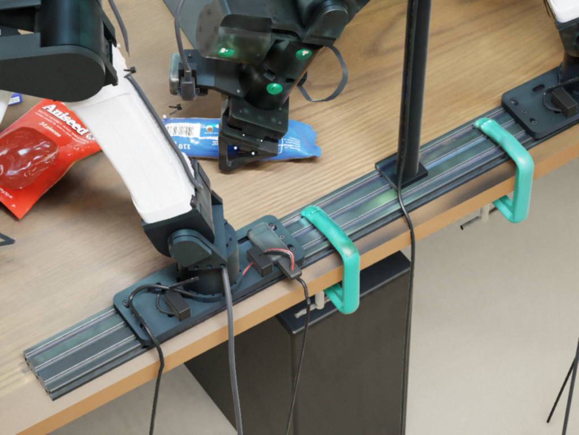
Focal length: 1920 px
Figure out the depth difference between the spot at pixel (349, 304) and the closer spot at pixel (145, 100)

Roughly 28 centimetres.

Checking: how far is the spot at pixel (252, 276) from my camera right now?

Roughly 198 centimetres.

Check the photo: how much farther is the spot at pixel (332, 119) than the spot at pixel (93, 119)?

Roughly 41 centimetres.

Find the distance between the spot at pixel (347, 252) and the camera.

Roughly 200 centimetres.

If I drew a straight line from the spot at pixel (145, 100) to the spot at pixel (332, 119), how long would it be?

Roughly 43 centimetres.

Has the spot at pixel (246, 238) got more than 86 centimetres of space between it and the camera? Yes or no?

Yes.

